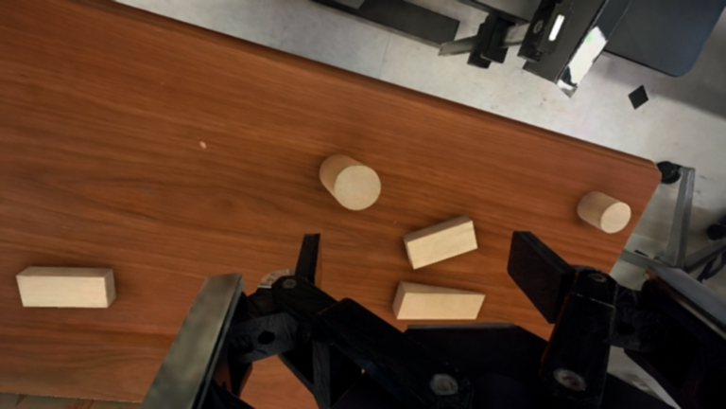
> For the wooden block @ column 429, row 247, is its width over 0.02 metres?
yes
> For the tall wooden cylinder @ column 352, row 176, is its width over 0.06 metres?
no
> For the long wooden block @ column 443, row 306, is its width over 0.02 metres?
yes
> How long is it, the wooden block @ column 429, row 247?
approximately 0.062 metres
